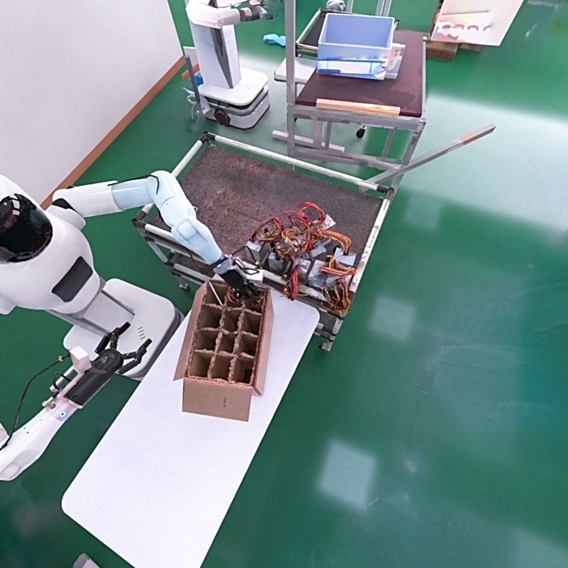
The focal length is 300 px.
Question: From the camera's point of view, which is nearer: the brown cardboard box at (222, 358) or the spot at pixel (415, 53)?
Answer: The closer one is the brown cardboard box at (222, 358).

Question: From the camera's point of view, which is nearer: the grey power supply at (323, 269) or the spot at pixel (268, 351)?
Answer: The closer one is the grey power supply at (323, 269).

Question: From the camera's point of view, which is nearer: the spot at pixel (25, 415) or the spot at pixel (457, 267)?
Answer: The closer one is the spot at pixel (25, 415).

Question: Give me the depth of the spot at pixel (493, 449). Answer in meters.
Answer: The spot at pixel (493, 449) sits about 1.68 metres away.

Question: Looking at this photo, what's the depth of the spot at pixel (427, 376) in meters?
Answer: I'd estimate 1.86 metres.

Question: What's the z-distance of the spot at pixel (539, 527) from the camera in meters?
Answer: Looks like 1.53 metres.

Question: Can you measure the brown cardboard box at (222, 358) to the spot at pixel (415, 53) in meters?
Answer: ~1.92 metres

